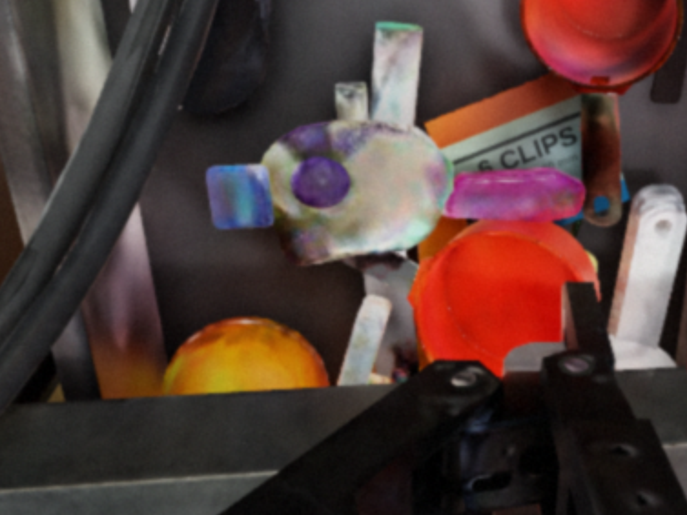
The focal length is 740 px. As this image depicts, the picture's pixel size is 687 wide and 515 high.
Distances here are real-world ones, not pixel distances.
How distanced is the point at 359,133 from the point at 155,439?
12.1 cm

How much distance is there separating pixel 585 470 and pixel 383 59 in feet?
0.723

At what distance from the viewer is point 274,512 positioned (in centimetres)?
9.1

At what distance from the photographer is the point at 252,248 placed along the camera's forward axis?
1.142 feet

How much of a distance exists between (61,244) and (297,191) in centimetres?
16.8

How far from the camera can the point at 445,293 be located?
13.08 inches

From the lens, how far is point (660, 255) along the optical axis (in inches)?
11.98

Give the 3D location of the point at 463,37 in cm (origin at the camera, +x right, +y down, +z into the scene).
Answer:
(5.0, -9.1, 29.8)

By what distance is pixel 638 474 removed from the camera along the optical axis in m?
0.085

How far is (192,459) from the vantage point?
0.767 ft

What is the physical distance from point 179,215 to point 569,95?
0.176 meters

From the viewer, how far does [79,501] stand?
232 millimetres

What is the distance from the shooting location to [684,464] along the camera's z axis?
21.9cm

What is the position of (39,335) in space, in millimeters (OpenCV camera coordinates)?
(-39, 10, 108)
